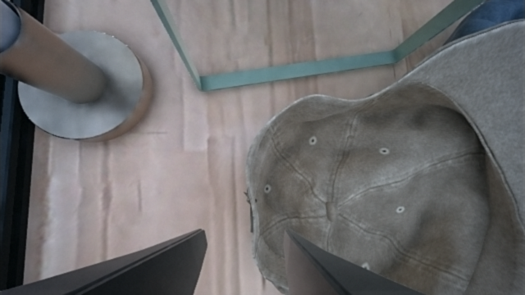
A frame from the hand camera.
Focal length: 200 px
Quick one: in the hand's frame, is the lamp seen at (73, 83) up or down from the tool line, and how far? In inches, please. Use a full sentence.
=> For the arm to point straight at the lamp seen at (73, 83), its up/down shift in the tool frame is 2.1 inches up.
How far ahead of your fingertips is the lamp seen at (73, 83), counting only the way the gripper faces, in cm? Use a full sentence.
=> The fingertips would draw even with the lamp seen at (73, 83) after a forward move of 8.9 centimeters.
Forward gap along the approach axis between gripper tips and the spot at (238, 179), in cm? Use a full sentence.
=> Along where the gripper points, the separation between its tips and the spot at (238, 179) is 9.3 centimeters.
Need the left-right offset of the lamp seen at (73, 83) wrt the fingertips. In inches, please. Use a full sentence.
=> Compared with the fingertips, the lamp seen at (73, 83) sits off to the side by 5.2 inches left.
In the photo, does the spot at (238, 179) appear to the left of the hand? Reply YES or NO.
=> YES
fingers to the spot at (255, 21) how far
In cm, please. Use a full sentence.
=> The spot at (255, 21) is located 21.8 centimeters from the end effector's fingertips.
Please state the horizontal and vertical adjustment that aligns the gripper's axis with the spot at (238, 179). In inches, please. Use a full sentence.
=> To center the spot at (238, 179) on the tool axis, the gripper moves 0.6 inches left and 1.5 inches down.
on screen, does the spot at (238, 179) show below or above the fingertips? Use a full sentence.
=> In the picture, the spot at (238, 179) is above the fingertips.
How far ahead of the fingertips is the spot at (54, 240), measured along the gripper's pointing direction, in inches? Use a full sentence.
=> The approach-axis offset between the TCP and the spot at (54, 240) is 2.0 inches.
